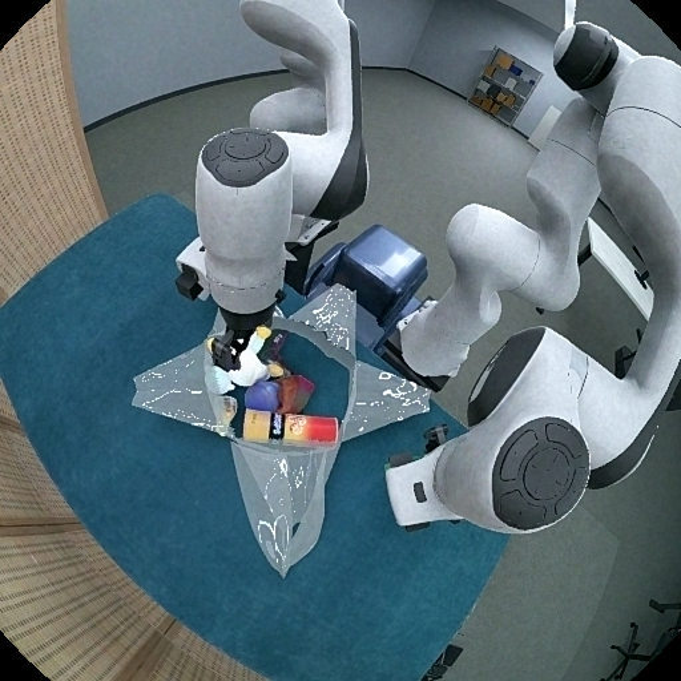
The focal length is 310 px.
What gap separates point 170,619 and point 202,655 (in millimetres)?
171

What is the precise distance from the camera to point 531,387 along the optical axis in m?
0.183

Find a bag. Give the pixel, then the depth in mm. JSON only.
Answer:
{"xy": [274, 468], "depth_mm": 470}

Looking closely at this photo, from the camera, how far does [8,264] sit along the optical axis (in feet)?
2.161

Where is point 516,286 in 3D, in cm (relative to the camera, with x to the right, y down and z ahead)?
(26.7, -8.2, 40.9)

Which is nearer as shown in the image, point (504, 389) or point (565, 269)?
point (504, 389)

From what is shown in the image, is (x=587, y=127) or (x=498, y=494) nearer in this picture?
(x=498, y=494)

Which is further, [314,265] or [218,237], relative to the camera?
[314,265]

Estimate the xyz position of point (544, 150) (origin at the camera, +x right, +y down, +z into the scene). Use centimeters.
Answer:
(28.7, -26.6, 30.8)

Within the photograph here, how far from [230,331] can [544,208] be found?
467 millimetres

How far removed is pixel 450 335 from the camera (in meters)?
0.562

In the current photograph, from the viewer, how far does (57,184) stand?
75.9cm

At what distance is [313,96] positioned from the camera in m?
0.455

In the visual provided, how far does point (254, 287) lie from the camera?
0.958 feet

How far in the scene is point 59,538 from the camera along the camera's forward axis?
0.530 m

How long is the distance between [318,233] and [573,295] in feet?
2.085

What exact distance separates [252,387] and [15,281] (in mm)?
1200

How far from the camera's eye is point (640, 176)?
5.01 inches
